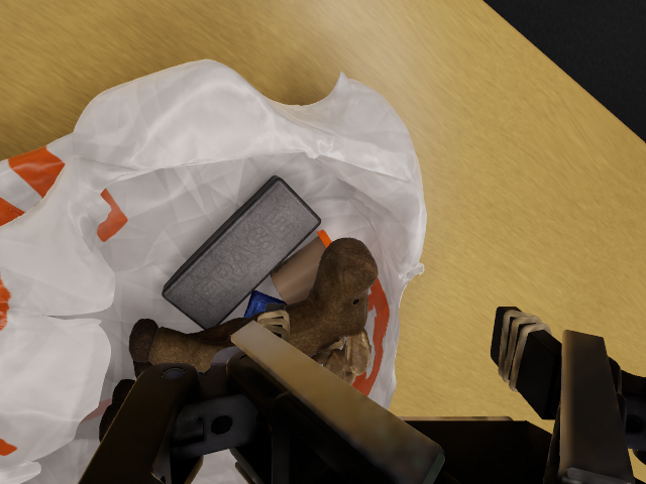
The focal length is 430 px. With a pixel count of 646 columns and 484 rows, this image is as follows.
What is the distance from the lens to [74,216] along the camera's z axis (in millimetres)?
214

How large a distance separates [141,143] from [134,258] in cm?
13.0

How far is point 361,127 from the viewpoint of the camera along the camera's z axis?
264 mm

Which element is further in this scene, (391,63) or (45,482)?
(391,63)

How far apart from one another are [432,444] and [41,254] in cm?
23.6

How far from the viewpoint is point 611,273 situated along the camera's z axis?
46.1cm

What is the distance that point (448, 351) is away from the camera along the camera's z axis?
0.433 metres

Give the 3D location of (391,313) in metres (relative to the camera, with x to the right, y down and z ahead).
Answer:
(0.058, 0.061, 0.367)

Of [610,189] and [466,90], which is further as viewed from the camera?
[610,189]

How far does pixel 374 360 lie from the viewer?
0.390 m

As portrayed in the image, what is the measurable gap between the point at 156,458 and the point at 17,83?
0.316 m

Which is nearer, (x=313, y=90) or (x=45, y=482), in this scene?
(x=45, y=482)

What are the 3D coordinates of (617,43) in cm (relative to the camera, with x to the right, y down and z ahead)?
(106.3, -71.6, 154.7)

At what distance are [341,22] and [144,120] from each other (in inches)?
7.44

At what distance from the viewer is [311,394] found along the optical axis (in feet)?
0.284

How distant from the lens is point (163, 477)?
0.277 feet

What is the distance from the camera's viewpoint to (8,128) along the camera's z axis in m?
0.299
